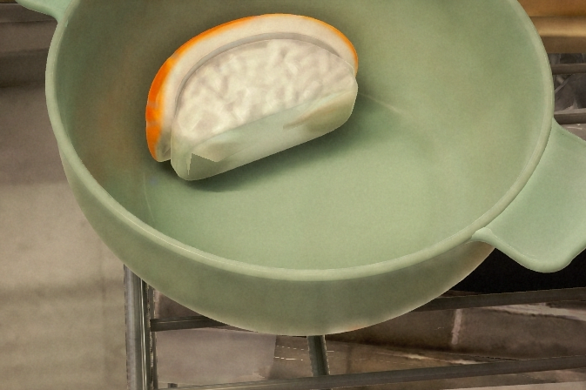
The breadth of the sushi toy seen at 239,70 is about 37 mm.
The longest side of the sushi toy seen at 239,70 is approximately 59 mm.
